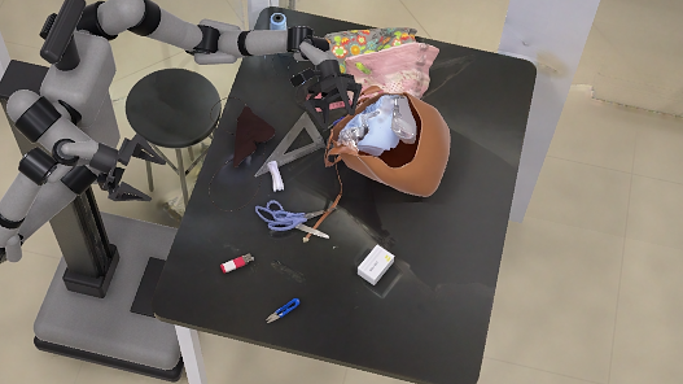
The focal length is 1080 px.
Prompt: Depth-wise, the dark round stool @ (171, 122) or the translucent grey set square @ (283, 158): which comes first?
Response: The translucent grey set square.

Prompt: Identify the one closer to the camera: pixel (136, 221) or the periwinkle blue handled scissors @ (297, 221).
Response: The periwinkle blue handled scissors @ (297, 221).

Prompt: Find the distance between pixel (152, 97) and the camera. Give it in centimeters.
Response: 333 cm.

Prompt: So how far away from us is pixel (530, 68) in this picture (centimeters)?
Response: 302 cm.

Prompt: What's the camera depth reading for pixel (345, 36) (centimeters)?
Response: 299 cm.

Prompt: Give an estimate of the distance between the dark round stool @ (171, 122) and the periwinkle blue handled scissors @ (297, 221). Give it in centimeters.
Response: 76 cm.

